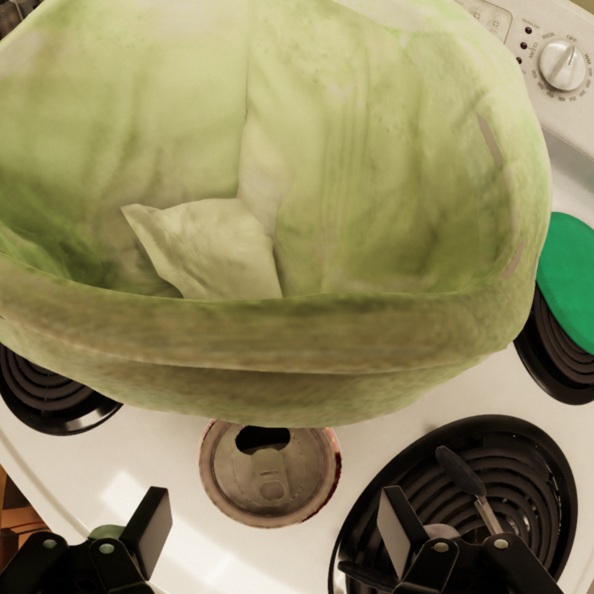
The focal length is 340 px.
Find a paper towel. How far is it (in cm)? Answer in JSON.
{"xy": [186, 244], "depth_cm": 25.9}
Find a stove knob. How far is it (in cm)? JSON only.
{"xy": [561, 73], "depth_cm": 19.2}
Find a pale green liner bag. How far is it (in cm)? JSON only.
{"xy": [236, 96], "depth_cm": 22.1}
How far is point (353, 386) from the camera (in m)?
0.080
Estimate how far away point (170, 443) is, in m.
0.223
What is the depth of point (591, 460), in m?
0.181
